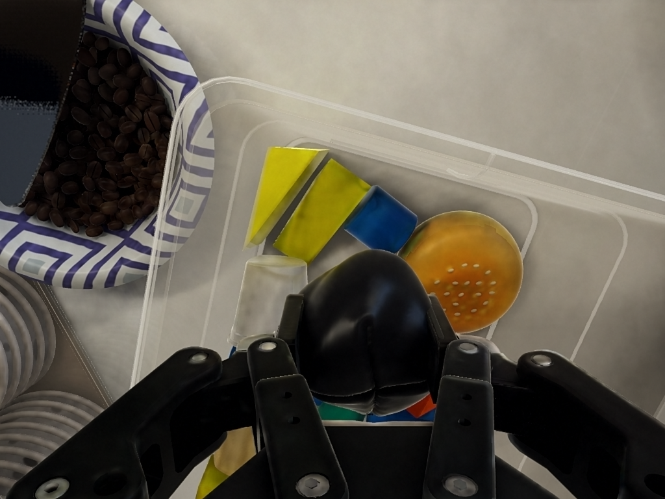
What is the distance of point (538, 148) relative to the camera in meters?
0.264

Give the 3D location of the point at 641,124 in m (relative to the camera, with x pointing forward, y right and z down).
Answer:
(0.260, 0.168, -0.068)

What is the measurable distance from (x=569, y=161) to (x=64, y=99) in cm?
26.0

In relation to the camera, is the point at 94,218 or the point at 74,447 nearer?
the point at 74,447

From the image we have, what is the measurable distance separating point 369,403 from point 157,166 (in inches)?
6.70

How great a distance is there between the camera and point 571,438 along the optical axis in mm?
126

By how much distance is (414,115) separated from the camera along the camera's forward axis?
0.260 m

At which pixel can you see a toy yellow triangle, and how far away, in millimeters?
(295,169), 239 millimeters

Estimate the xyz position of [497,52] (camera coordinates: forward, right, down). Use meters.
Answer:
(0.250, 0.086, -0.103)

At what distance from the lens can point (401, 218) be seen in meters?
0.248

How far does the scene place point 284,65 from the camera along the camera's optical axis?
0.253m

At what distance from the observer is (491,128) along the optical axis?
26.1 cm

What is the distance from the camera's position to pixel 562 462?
12.3 centimetres

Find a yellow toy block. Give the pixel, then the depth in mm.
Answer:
(343,186), 240 mm

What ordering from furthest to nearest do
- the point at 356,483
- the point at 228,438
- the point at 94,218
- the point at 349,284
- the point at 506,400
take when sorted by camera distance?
the point at 228,438 > the point at 94,218 > the point at 349,284 > the point at 506,400 > the point at 356,483

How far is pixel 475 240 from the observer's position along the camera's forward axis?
0.834ft

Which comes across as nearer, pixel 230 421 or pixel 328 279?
pixel 230 421

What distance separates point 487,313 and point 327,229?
0.330 feet

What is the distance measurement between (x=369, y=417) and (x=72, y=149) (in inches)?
8.79
